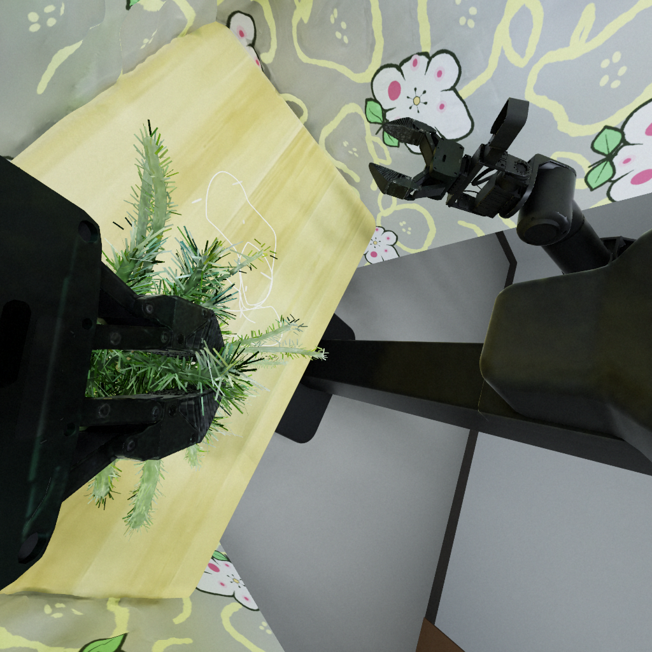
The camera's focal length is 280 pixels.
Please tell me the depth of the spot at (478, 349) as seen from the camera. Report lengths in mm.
About 595 millimetres.
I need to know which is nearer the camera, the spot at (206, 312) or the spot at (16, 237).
The spot at (16, 237), I think.
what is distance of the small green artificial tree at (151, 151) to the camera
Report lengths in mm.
Looks like 135 millimetres.
